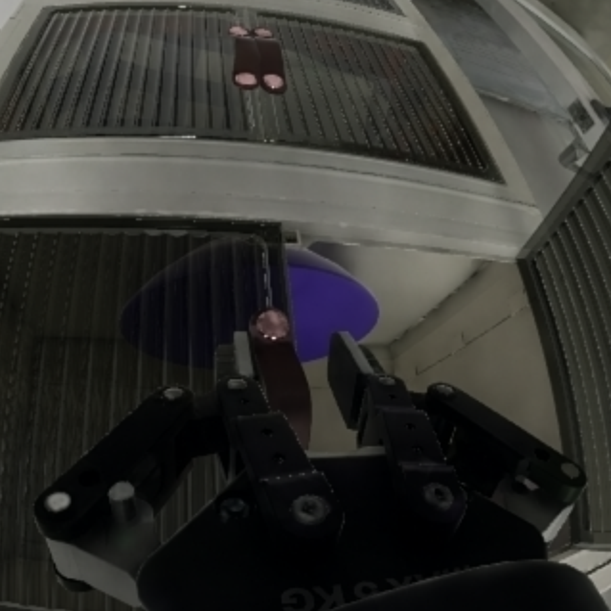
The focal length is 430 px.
What distance is point (271, 460) from the camera at in millimeters? Just the number.

84

Is point (520, 198) nearer the camera than point (408, 441), or is it the reverse?

point (408, 441)

distance point (464, 535) and point (408, 441)
Measure in millimeters. Just the number.

26

Tell me the distance from the viewpoint to point (520, 39). Measure in millimeters. Just the number.

654

Point (366, 205): less than 600 mm from camera? True or false?

true

how far apart point (366, 205) and point (320, 221)
Measure in millimeters. Just the number.

36

